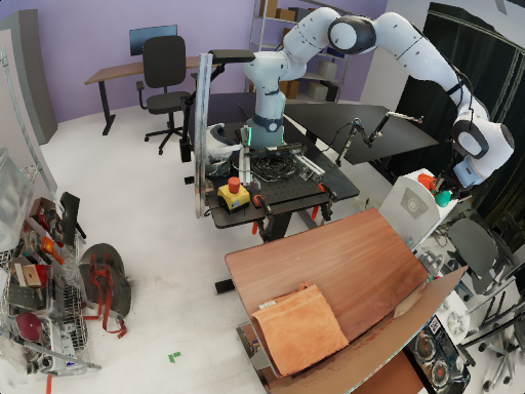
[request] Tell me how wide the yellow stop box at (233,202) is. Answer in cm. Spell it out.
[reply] ten centimetres
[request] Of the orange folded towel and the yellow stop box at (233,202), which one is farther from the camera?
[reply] the yellow stop box
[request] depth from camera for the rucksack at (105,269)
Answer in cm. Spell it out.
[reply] one hundred one centimetres
